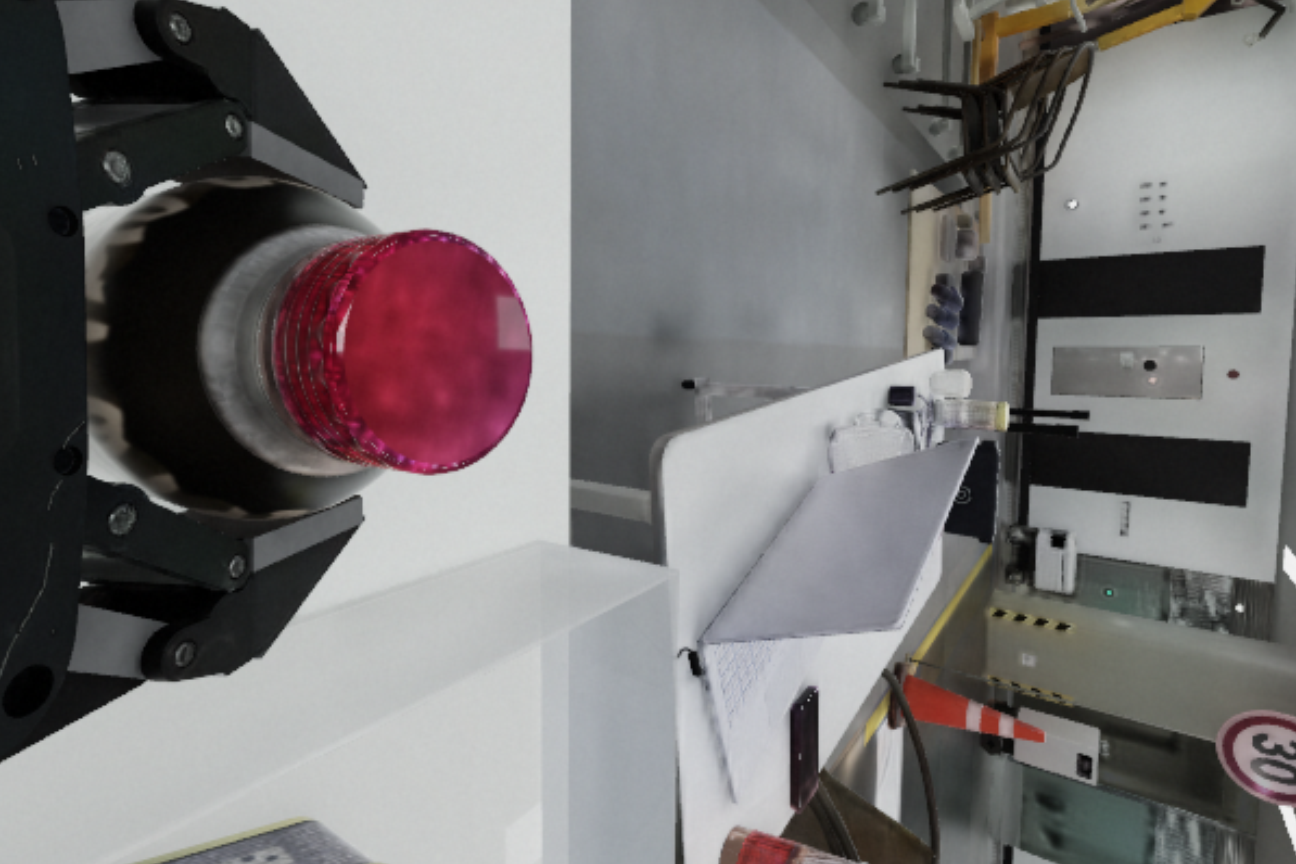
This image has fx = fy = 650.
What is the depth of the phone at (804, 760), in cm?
91.8
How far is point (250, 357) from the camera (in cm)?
9.8
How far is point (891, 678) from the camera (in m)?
1.75
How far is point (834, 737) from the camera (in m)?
1.06
